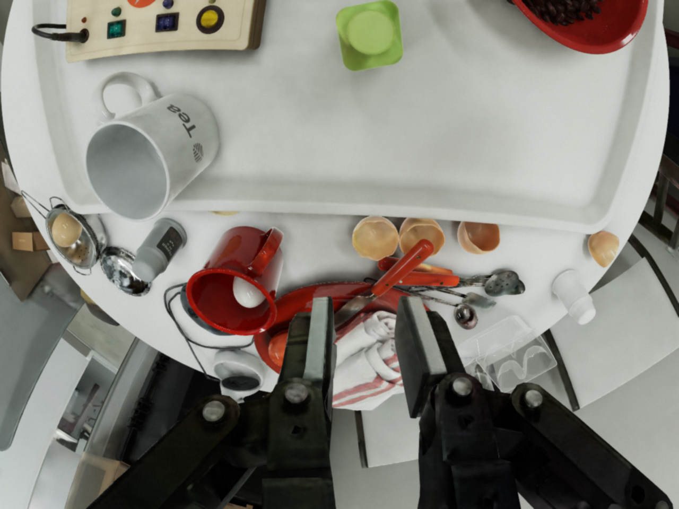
Judging from the image, how far is the eggshell at (380, 238) from the white mug at (151, 174)?
Answer: 234 mm
Judging from the image, how far is the small white bottle at (569, 280) from the red mug at (233, 249)?
Answer: 408 mm
Judging from the image, how far is the green bottle at (371, 30) from the red-handled knife at (413, 254)?
Answer: 202 mm
